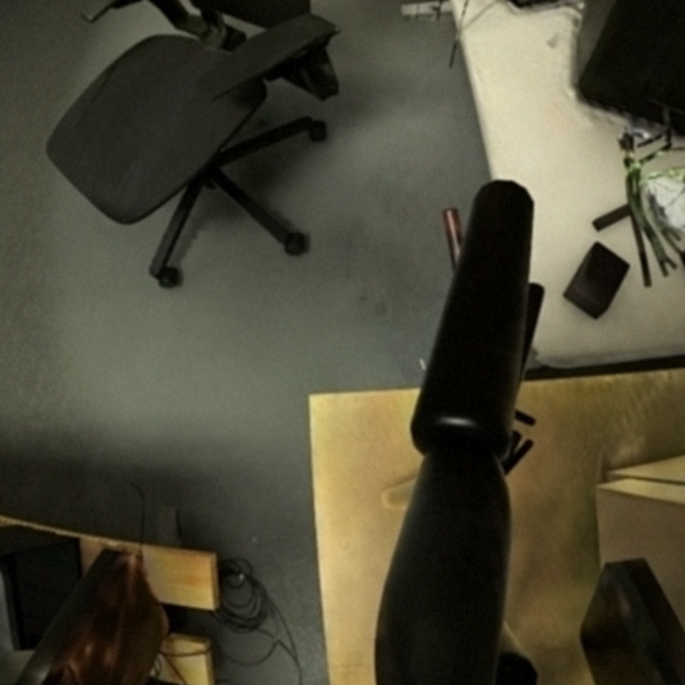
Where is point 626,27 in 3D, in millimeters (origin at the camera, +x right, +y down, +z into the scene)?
(290, -342, 366)

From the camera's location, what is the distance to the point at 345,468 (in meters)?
0.272

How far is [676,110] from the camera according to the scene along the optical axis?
17.14 inches

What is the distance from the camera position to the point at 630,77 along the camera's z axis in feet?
1.410

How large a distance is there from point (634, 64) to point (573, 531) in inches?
19.82

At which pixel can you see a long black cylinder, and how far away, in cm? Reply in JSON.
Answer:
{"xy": [463, 564], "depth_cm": 5.2}

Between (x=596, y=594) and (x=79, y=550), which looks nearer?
(x=596, y=594)

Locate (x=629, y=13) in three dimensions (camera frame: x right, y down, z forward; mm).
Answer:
(283, -347, 347)

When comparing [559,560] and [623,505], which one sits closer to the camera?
[623,505]

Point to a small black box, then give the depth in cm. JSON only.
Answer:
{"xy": [607, 266], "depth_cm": 41.6}

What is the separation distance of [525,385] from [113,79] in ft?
3.892

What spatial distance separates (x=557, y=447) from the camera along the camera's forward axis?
0.259 metres

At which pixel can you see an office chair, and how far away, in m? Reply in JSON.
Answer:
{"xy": [192, 102], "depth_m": 0.910}

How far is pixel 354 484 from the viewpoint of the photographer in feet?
0.885

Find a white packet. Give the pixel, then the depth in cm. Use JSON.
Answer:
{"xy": [674, 200], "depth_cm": 44.6}

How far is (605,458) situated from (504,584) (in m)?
0.244

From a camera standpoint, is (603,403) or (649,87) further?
(649,87)

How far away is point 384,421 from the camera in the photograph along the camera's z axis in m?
0.275

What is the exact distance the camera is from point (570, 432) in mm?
259

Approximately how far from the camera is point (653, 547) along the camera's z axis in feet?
0.476

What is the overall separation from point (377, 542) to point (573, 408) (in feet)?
0.466
